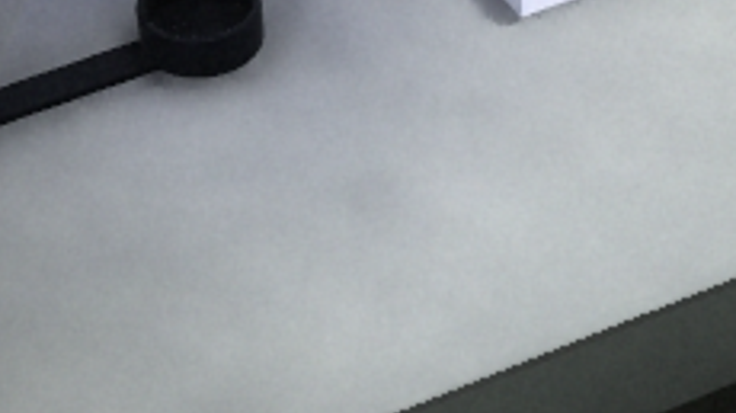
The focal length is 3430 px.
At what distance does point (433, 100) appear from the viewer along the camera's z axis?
1.998 feet

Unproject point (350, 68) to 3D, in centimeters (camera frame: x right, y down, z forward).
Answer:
(-0.3, -2.5, 61.7)

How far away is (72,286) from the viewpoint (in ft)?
1.892

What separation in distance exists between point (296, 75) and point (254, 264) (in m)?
0.050

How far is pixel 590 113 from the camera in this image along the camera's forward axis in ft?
1.983

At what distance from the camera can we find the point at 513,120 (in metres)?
0.604

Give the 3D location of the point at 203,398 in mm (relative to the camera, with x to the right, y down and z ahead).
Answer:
(-27, 31, 555)

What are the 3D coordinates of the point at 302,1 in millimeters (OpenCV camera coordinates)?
(-12, -38, 632)

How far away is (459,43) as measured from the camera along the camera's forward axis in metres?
0.621

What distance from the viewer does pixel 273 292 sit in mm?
573

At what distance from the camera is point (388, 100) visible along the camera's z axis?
0.610 m

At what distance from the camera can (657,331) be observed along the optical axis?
22.40 inches

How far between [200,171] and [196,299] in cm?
3.3

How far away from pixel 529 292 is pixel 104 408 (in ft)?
0.241

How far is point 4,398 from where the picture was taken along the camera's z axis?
21.94 inches
